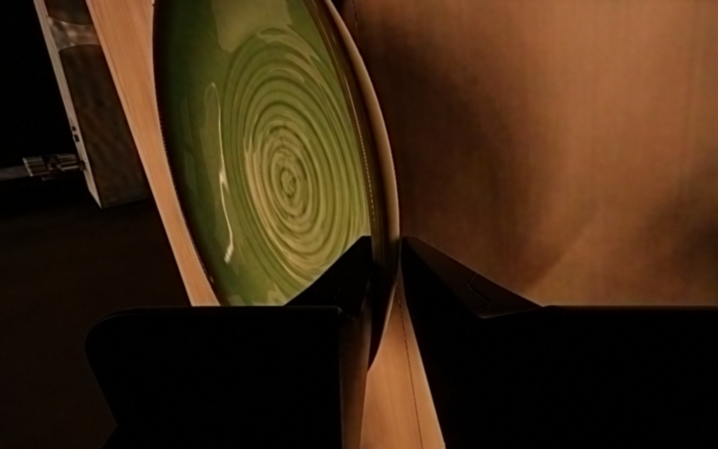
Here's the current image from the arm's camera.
- camera distance pixel (414,140) minus pixel (314,13): 9.1 cm
- pixel (712,199) distance to camera: 10.3 cm
- nearer item, pixel (244,233) vs pixel (593,52): pixel (593,52)
